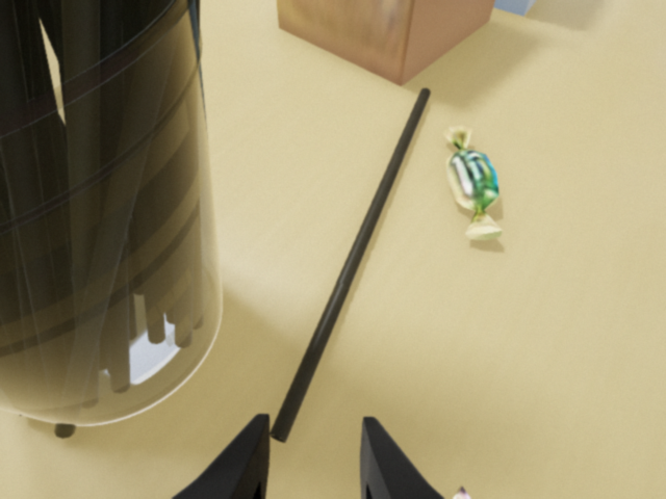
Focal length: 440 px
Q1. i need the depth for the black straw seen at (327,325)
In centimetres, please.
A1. 15.9 cm

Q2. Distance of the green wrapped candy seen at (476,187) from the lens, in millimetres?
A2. 195 mm

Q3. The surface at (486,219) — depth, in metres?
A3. 0.186 m

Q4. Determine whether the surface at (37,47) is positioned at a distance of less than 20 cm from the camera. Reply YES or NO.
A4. YES

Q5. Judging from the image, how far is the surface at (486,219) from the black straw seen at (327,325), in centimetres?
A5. 8.2 cm

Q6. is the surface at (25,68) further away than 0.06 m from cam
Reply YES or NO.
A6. YES

